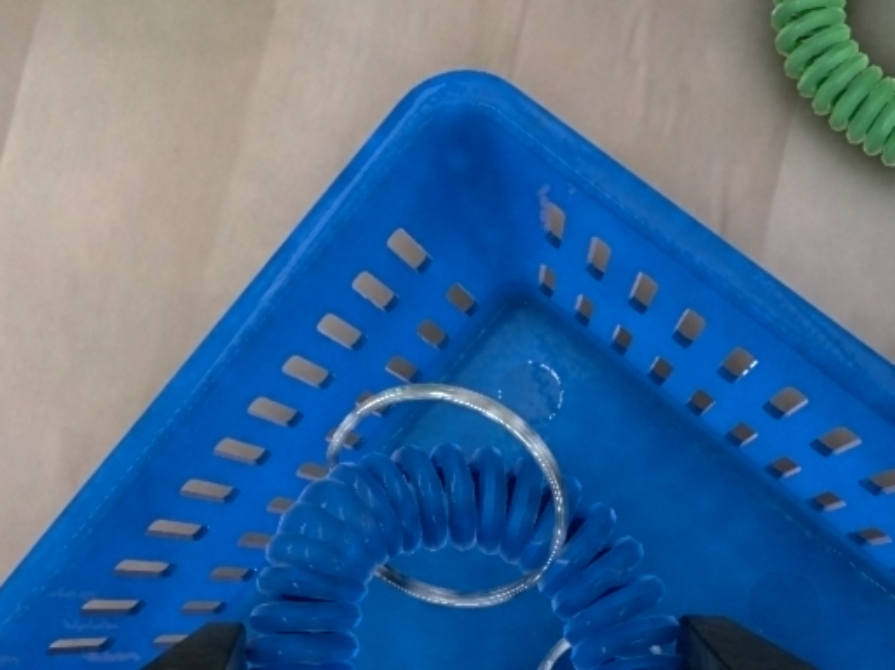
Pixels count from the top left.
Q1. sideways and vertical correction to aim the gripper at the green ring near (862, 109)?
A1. 6.4 centimetres to the right, 5.2 centimetres up

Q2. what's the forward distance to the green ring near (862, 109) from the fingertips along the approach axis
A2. 7.2 centimetres

